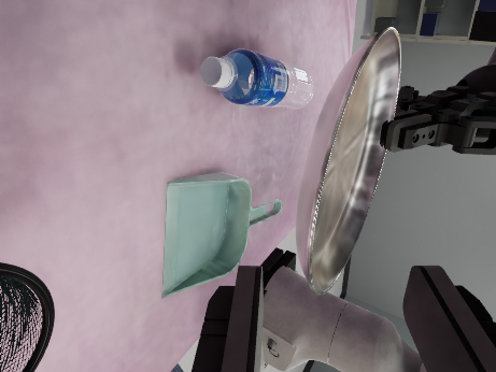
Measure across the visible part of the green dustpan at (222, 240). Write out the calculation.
Physical span ≈ 14.3 cm
Opposite edges: (221, 277), (225, 173)
Span in pixels = √((225 - 221)² + (277 - 173)²) = 104 px
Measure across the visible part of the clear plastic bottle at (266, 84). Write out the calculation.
Physical span ≈ 6.0 cm
Opposite edges: (262, 107), (271, 57)
Span in pixels = √((271 - 262)² + (107 - 57)²) = 51 px
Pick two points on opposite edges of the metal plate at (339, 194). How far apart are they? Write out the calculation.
Physical span ≈ 10.8 cm
Opposite edges: (308, 285), (382, 29)
Span in pixels = √((382 - 308)² + (285 - 29)²) = 266 px
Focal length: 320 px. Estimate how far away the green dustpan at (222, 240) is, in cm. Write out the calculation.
Distance = focal length × physical span / span in pixels = 320 × 14.3 / 104 = 44.0 cm
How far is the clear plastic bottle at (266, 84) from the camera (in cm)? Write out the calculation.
Distance = focal length × physical span / span in pixels = 320 × 6.0 / 51 = 37.6 cm
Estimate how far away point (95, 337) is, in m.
0.307
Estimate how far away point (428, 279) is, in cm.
8.5
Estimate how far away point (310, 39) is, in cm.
56.8
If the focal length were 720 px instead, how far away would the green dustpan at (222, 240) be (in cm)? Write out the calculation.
Distance = focal length × physical span / span in pixels = 720 × 14.3 / 104 = 99.0 cm
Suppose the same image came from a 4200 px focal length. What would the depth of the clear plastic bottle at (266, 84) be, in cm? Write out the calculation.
Distance = focal length × physical span / span in pixels = 4200 × 6.0 / 51 = 494.1 cm
